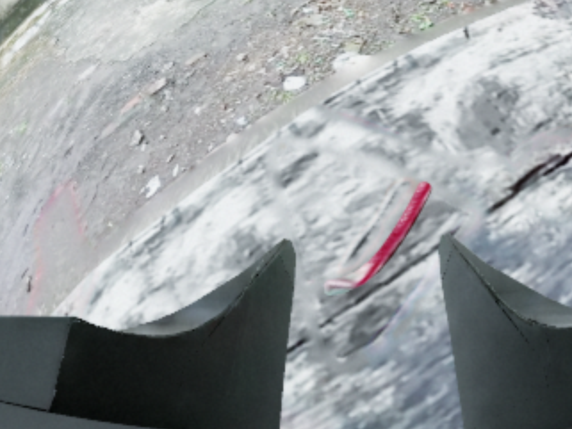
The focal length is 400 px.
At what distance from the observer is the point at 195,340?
2.89 inches

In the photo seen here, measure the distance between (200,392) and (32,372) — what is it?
0.039m

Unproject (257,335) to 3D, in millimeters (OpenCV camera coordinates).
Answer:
(-8, 33, 107)

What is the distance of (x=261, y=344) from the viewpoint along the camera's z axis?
11.0cm

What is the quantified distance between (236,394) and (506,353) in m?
0.063

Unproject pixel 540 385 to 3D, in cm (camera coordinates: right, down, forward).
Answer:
(4.1, 2.8, 5.3)

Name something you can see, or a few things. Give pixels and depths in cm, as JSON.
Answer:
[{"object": "thin red strip", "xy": [369, 269], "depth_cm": 21.9}]

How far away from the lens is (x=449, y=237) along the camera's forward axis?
0.427 feet

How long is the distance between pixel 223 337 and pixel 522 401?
0.064 m

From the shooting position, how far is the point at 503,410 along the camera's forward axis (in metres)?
0.070

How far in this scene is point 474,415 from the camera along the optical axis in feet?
0.305

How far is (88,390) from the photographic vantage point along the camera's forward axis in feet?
0.142

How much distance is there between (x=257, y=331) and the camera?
0.353ft

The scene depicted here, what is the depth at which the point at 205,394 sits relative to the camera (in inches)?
2.93

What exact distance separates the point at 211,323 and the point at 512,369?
0.062 meters
